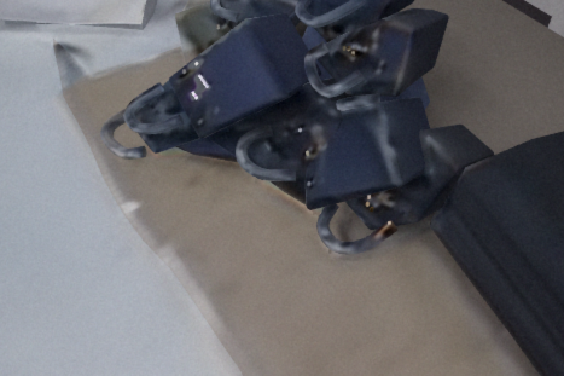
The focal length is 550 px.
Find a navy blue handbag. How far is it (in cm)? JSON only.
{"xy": [271, 46], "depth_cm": 96.5}
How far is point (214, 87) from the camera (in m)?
0.95
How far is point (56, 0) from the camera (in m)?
1.23
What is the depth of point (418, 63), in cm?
95.0
